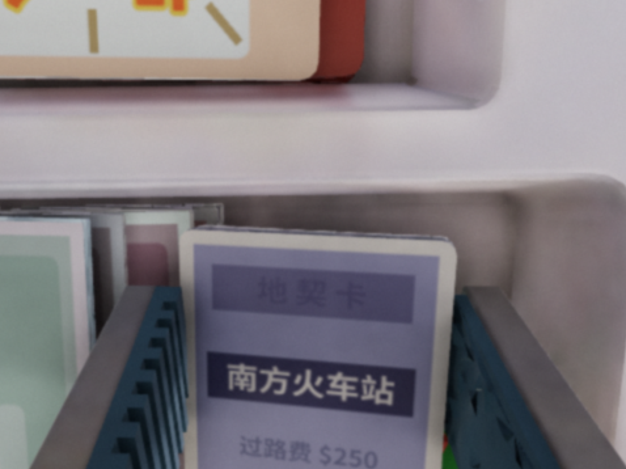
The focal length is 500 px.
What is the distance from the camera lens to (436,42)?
8.7 centimetres

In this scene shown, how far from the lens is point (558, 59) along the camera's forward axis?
0.072m

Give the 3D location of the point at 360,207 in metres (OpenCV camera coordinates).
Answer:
(0.010, -0.006, 0.102)

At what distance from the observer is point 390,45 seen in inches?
3.76

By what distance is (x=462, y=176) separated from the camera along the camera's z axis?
75 mm

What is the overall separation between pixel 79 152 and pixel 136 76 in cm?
1.8

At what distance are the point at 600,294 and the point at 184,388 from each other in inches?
2.77

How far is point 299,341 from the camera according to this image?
0.080 metres

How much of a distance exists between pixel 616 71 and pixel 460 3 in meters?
0.025

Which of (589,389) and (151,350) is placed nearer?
(151,350)

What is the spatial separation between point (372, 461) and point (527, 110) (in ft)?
0.196

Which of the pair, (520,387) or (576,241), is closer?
(520,387)

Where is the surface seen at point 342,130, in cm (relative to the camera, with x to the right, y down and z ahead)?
(0.4, -1.5, 7.2)

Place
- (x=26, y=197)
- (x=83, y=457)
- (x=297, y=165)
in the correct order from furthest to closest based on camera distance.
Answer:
1. (x=26, y=197)
2. (x=297, y=165)
3. (x=83, y=457)

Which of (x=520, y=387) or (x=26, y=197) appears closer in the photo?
(x=520, y=387)

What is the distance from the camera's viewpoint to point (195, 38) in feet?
0.258

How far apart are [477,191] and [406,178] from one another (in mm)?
32

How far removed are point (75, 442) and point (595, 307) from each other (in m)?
0.081

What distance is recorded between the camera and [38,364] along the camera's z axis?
8.4 centimetres

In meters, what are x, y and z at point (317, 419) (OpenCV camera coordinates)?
(0.001, 0.030, 0.082)

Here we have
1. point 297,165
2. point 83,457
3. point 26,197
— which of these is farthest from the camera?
point 26,197

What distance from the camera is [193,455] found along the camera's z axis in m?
0.086

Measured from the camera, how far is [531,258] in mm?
101
